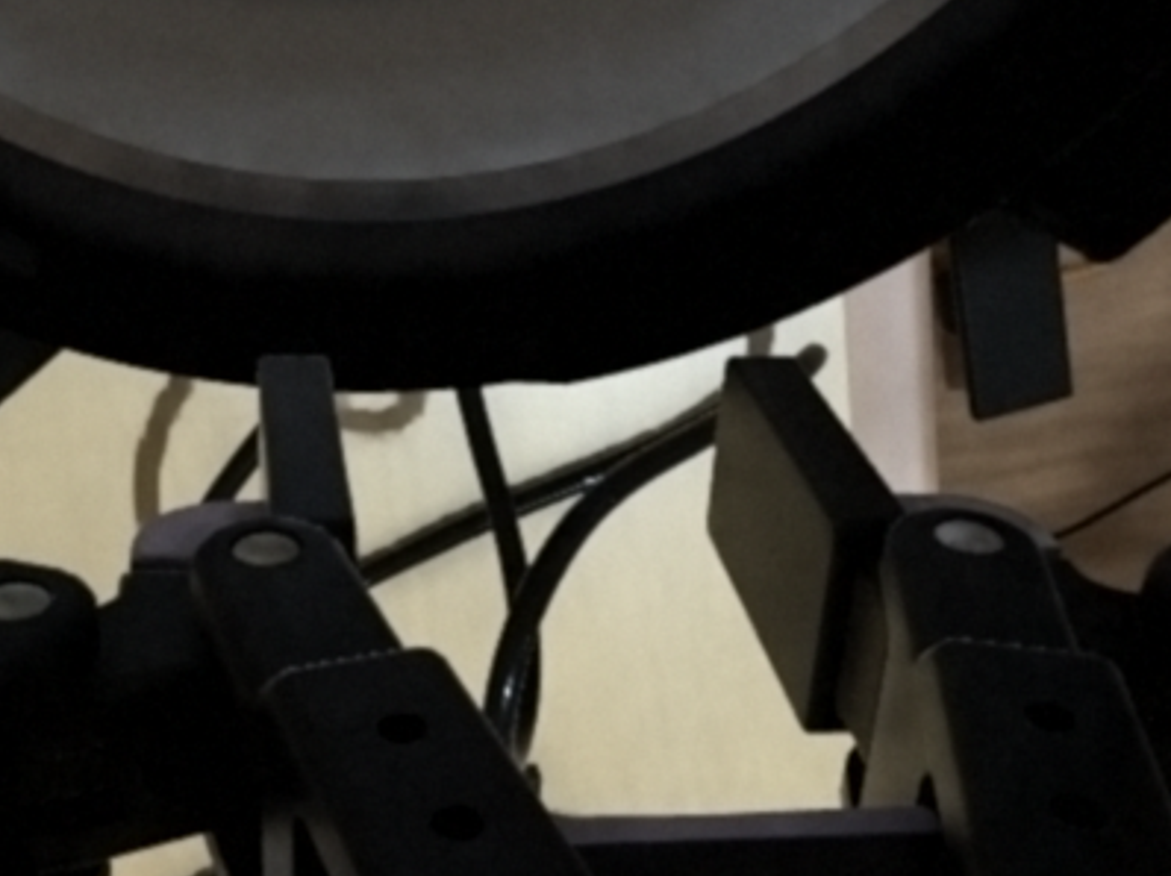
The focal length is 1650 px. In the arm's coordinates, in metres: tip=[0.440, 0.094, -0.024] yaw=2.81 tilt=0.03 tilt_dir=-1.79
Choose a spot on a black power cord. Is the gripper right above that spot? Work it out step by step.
Black power cord: pixel (636, 465)
Spot straight below the gripper: (447, 242)
Offset right in the image ~ 0.056 m
Offset up in the image ~ -0.079 m
Image right, in the arm's axes = (cos(yaw), sin(yaw)) = (cos(2.81), sin(2.81)) = (-0.946, 0.326)
Image up, in the arm's axes = (-sin(yaw), cos(yaw)) = (-0.326, -0.946)
Move = offset right * image right + offset up * image up = 0.056 * (-0.946, 0.326) + (-0.079) * (-0.326, -0.946) = (-0.027, 0.093) m
New position = tip + move = (0.440, 0.094) + (-0.027, 0.093) = (0.413, 0.187) m
Length of the move = sqrt((-0.027)**2 + 0.093**2) = 0.097 m
Lined up (within 0.02 m)? 0.097 >= 0.02, so no
